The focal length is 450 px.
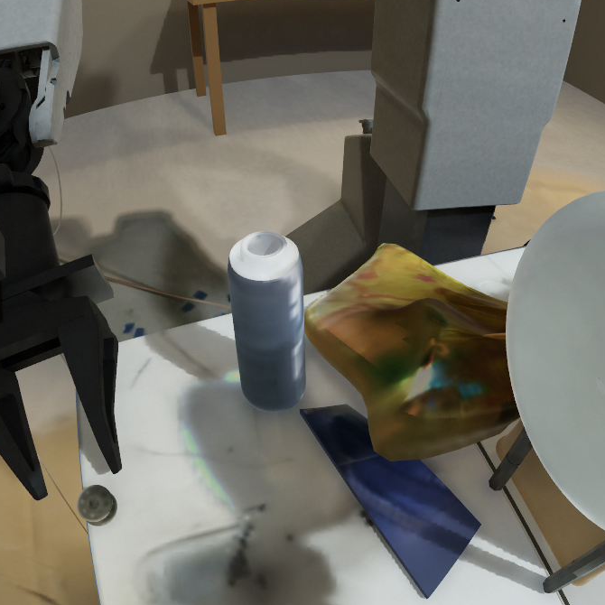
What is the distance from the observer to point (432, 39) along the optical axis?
36.9cm

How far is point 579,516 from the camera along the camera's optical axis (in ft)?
0.584

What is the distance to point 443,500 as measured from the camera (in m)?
0.220

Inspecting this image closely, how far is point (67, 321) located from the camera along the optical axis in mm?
188

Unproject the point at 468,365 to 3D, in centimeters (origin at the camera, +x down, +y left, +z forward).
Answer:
(3.2, -8.7, 22.5)

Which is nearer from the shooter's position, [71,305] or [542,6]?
[71,305]

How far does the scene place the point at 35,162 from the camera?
0.828ft

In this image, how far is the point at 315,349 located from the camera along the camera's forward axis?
297 mm

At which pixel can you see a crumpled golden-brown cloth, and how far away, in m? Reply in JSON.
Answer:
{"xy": [381, 323], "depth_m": 0.272}

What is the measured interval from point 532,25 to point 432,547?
1.561 ft

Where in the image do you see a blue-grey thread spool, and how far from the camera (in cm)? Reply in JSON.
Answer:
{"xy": [273, 296], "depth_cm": 19.9}

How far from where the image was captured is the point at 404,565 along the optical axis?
198mm

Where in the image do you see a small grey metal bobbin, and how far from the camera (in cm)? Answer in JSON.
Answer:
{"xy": [95, 498], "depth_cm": 21.6}

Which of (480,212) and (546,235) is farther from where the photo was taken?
(480,212)

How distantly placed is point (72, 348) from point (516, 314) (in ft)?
0.595

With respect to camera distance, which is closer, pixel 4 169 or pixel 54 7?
pixel 4 169

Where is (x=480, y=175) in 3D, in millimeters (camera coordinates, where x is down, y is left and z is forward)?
(-153, -210, 494)

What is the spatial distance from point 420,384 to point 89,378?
15.9 centimetres

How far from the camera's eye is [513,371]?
0.124 metres

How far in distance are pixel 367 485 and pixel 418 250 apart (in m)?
0.411
